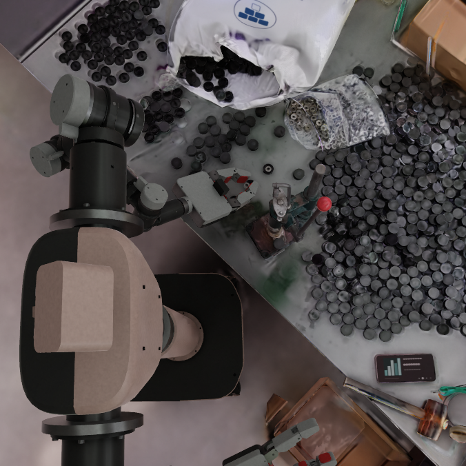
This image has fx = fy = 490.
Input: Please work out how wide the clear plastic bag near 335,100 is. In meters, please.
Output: 0.29 m wide.
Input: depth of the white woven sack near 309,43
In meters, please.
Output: That's 1.53 m.
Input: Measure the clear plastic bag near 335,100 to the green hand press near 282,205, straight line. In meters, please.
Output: About 0.50 m.
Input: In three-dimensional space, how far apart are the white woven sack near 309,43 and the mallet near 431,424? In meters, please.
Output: Close to 1.19 m.
